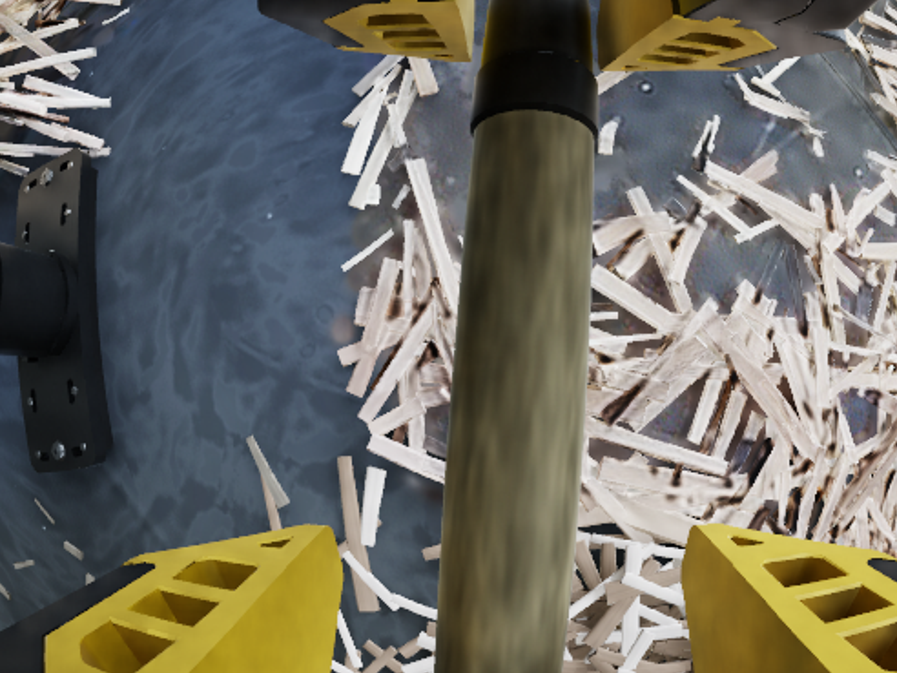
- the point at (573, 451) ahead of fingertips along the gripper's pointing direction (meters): 0.01
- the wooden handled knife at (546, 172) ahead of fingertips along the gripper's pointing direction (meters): 0.03
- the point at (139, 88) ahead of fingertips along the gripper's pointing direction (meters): 0.24
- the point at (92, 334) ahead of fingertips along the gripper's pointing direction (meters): 0.16
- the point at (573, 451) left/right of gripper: right
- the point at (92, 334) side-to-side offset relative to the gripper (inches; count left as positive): 10
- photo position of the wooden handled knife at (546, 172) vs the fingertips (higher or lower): higher
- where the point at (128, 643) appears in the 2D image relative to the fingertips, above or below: below
